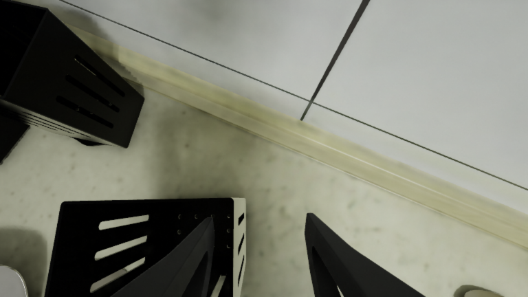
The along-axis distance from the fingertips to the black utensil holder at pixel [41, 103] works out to 2.3in.
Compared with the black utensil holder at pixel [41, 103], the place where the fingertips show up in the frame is lower.
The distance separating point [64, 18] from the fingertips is 10.3in.
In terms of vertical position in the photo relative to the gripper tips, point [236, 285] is further down.
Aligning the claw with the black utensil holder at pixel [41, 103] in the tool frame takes 5.4in to the left and 1.8in up.
